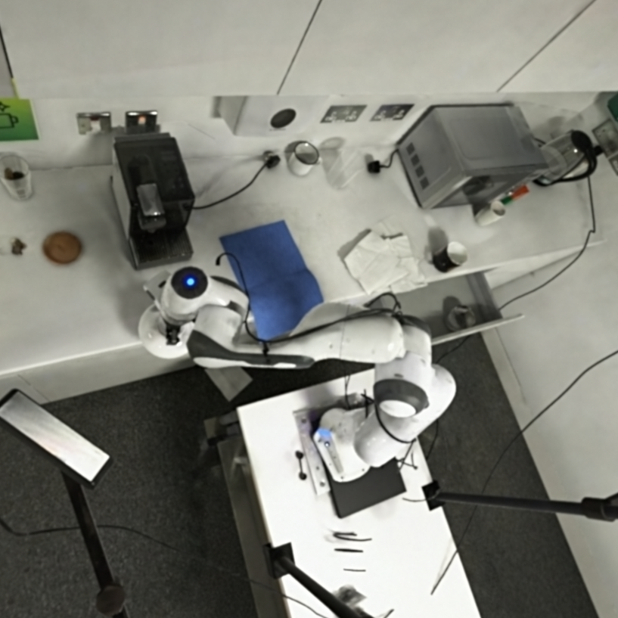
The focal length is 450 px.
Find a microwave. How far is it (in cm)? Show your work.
Position in the image: (455, 158)
Edge pixels: (410, 177), (530, 129)
Span in the image = √((530 - 410)² + (177 - 129)²) = 129 px
True span ≈ 49.0 cm
Depth = focal length × true span / span in the image = 450 × 49.0 / 129 = 170.9 cm
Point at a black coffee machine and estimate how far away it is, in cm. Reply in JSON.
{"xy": [167, 187], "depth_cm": 118.6}
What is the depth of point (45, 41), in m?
0.629
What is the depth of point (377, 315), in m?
0.868
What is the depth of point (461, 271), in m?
1.736
